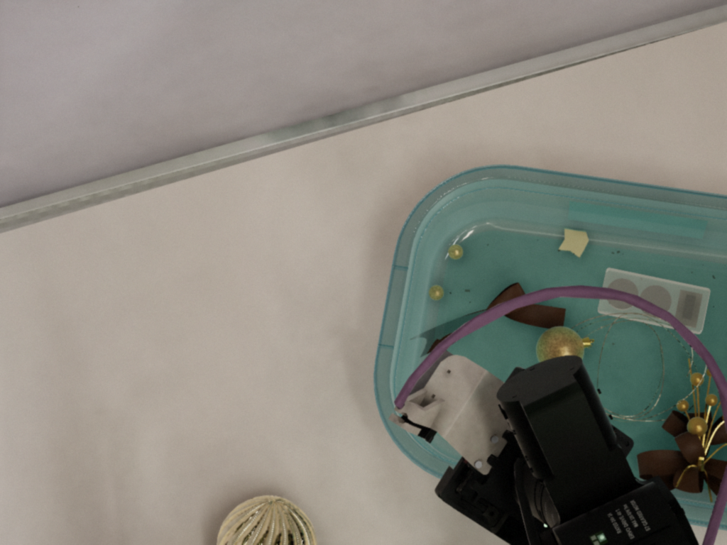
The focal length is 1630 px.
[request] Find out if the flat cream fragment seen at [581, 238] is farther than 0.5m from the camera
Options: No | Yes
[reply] Yes
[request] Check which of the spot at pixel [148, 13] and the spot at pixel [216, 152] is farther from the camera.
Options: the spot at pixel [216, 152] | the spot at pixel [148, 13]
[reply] the spot at pixel [216, 152]
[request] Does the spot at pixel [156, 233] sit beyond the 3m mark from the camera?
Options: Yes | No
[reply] No
